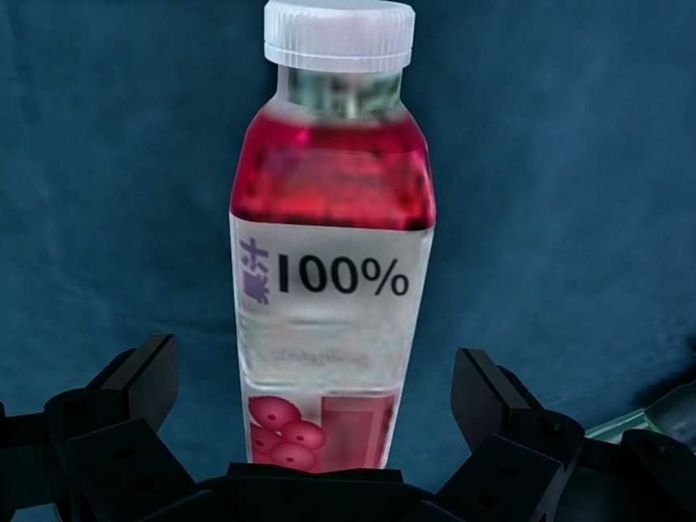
Query: State how much farther from the camera the point at column 381, row 453 is than the point at column 349, row 15. I need it in mm. Tell me briefly.
Result: The point at column 381, row 453 is 76 millimeters farther back.
Query: Could you work out the distance between the point at column 281, row 183 and the point at column 634, row 188, in mm? Tell me briefly.
Result: Looks like 142 millimeters.
Query: Would you say the point at column 634, row 188 or the point at column 281, row 183 is farther from the camera? Tell me briefly.
Result: That would be the point at column 634, row 188.
